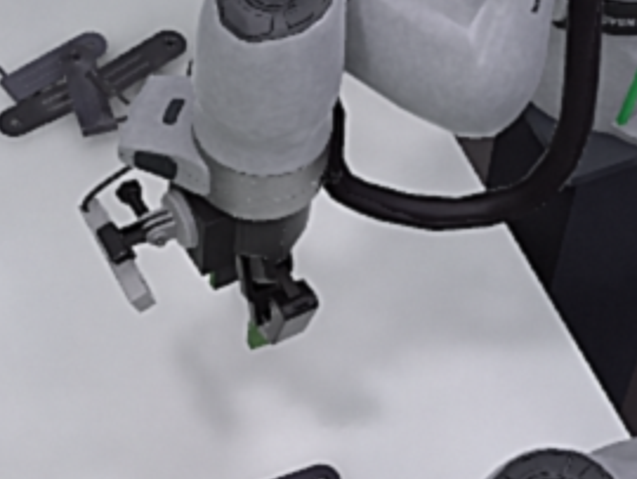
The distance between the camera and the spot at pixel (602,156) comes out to 5.4 ft.
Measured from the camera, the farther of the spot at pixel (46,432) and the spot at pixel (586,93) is the spot at pixel (46,432).
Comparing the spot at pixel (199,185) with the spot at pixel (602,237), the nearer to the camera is the spot at pixel (199,185).
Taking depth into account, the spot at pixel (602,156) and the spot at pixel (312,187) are 1.5 ft apart.
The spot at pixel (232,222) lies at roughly 4.1 ft from the camera.
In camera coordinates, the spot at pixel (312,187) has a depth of 4.1 ft.
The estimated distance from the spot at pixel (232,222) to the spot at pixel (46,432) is 1.0 ft.
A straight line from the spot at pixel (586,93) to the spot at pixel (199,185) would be 0.8 ft long.
